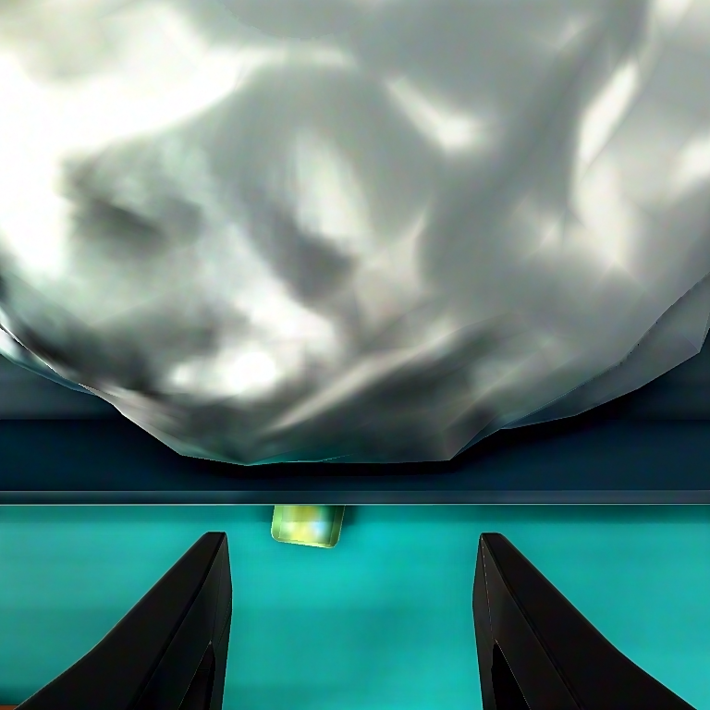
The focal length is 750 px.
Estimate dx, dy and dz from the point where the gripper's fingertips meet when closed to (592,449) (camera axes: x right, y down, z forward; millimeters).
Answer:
(36, -16, 5)

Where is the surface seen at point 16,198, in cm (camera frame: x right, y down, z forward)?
(-3.4, -1.6, 7.6)

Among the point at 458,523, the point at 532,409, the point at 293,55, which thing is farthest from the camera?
the point at 458,523

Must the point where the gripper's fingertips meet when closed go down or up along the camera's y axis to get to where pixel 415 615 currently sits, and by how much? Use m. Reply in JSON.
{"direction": "down", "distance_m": 0.019}

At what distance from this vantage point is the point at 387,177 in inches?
2.78

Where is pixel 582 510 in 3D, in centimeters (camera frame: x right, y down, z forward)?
(4.1, 2.8, 13.3)

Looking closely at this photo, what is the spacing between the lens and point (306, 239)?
0.075 m

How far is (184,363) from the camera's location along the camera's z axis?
0.085 metres

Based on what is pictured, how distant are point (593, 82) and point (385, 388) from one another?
40mm

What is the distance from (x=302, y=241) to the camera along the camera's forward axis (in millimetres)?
75

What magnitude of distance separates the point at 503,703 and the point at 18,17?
0.093m

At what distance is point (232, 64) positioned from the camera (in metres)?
0.065

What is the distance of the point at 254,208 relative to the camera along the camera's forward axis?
0.242ft

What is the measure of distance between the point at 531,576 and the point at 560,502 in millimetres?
18

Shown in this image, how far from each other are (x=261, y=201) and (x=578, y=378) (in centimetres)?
4.5

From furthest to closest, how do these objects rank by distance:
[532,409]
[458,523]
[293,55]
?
[458,523]
[532,409]
[293,55]

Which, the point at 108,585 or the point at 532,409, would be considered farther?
the point at 108,585

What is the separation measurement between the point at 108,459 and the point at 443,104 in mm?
73

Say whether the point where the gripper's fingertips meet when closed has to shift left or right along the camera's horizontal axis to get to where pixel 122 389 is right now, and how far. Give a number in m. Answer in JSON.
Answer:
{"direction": "left", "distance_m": 0.027}

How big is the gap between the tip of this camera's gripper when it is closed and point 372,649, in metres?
0.044

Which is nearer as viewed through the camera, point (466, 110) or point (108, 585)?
point (466, 110)

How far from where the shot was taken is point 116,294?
0.081 metres

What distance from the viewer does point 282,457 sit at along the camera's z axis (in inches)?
3.76

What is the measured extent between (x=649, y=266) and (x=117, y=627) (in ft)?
0.228

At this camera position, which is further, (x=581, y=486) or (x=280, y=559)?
(x=280, y=559)

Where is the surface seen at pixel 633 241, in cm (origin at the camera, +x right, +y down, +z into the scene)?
(3.1, -1.3, 8.3)

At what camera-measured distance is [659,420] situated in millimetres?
122
